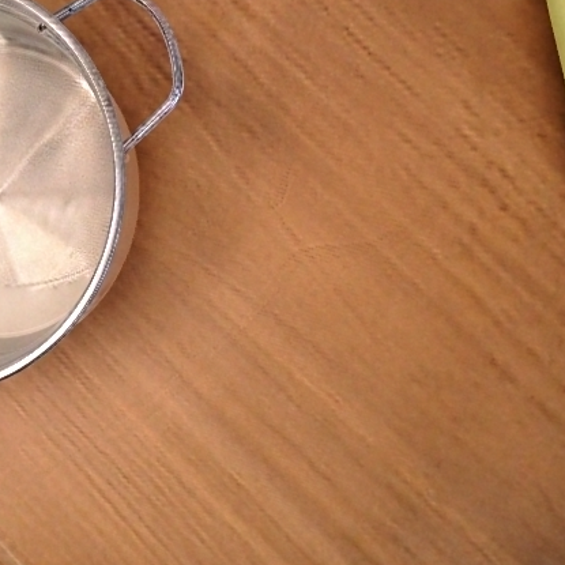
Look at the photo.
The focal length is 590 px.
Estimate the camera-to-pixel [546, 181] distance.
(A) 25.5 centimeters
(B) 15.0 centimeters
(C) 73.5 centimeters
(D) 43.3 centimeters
B
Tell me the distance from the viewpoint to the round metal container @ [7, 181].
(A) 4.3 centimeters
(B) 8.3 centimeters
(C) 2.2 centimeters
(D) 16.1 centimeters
D
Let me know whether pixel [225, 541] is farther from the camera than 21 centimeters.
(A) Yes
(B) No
B
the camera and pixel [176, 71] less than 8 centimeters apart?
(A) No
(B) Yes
A
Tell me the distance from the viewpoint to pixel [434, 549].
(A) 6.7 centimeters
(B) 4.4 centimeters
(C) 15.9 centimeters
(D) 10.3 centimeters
C
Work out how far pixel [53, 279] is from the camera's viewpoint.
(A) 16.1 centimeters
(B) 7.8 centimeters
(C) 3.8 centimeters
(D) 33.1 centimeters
A
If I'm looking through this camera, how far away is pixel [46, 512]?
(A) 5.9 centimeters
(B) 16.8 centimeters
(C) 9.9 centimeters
B
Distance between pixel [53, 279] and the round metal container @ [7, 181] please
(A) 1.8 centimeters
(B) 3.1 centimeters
B
